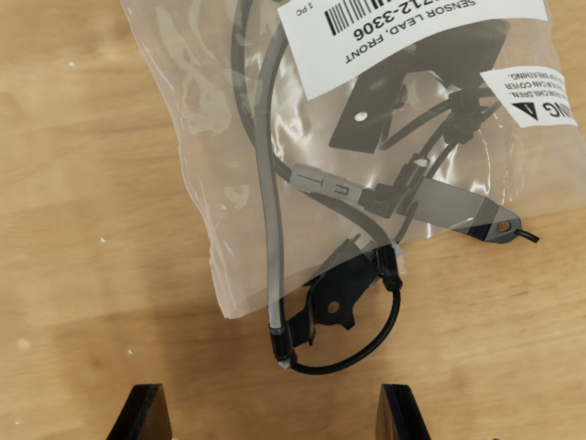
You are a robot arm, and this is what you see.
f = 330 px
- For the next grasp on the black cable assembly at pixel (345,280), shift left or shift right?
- right
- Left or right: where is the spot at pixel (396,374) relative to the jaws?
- right
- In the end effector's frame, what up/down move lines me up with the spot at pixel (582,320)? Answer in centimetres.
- down: 6.5 centimetres
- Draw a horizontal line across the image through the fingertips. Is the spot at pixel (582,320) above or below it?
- above
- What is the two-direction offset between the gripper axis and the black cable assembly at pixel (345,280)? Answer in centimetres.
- right: 3.4 centimetres; down: 1.5 centimetres
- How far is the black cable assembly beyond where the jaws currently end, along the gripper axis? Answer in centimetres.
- ~8.5 centimetres
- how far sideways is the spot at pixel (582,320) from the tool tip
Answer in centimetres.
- right: 20.0 centimetres
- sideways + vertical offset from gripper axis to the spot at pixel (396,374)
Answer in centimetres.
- right: 7.6 centimetres; down: 10.3 centimetres
